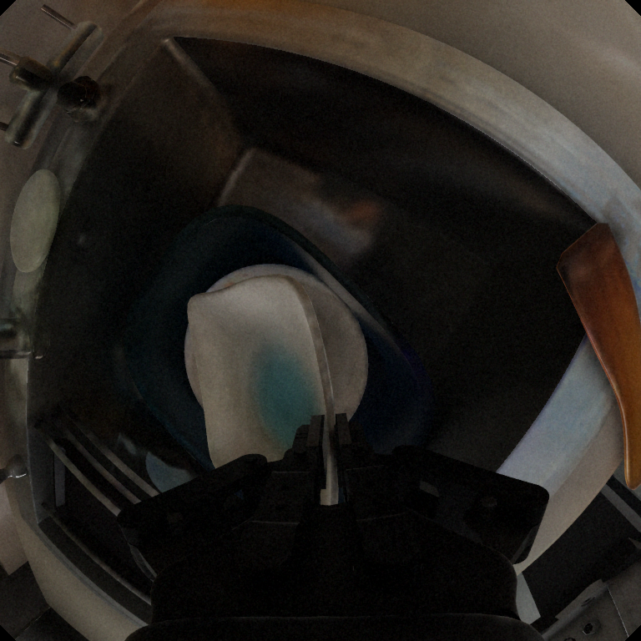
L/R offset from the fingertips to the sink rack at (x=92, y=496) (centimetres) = 28.8 left
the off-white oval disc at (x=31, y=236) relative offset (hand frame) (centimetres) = 24.1 left / 12.5 up / 2.2 forward
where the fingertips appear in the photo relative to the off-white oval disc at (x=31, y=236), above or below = below
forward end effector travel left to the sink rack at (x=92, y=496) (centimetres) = 9.2
